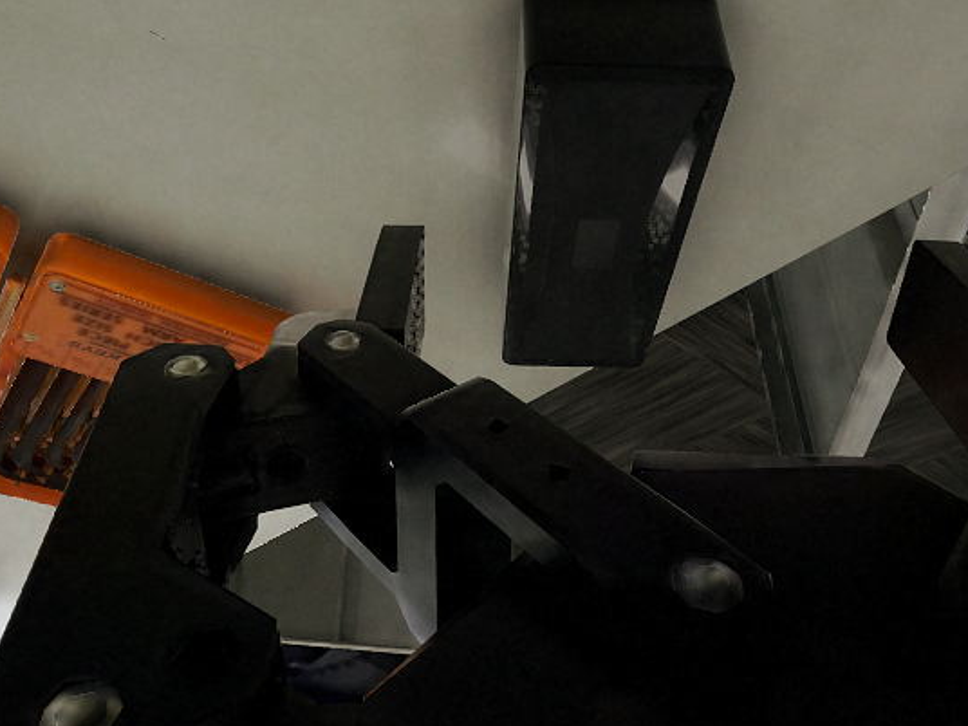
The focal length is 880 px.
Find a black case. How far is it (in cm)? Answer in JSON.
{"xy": [593, 138], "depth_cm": 21.0}
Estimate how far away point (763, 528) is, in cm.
8.9
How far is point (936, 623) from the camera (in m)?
0.076
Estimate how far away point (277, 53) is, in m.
0.228
